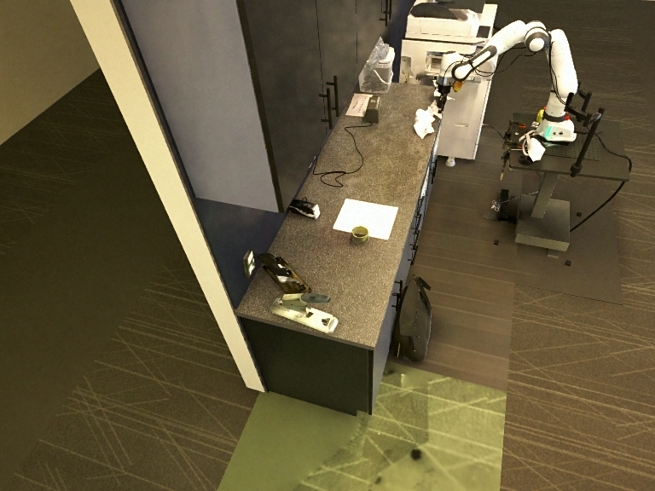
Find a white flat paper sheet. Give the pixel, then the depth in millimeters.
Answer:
(367,215), 2326 millimeters

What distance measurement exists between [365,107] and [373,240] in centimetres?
118.4

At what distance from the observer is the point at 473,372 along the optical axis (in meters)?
2.63

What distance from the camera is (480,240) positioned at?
329.2cm

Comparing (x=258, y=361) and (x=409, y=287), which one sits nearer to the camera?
(x=258, y=361)

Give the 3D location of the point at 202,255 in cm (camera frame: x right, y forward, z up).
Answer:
(-48.1, 174.2, -3.8)

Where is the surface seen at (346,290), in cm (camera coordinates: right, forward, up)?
(8.6, 202.4, -20.0)

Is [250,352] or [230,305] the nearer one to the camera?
[230,305]

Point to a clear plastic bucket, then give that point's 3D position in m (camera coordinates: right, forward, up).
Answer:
[380,84], at (0.359, 3.048, 1.082)

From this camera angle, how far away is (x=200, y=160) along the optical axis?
137.2 centimetres

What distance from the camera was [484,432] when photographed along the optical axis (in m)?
2.40

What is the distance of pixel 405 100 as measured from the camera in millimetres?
3027

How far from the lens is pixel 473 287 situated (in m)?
3.02

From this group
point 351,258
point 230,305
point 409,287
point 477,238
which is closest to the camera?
point 230,305

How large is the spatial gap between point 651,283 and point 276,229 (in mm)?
2483

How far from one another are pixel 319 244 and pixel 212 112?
1095 mm

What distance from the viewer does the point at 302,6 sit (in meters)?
1.26

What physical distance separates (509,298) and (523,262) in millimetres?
344

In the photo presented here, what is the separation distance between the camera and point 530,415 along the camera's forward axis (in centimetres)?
244.6
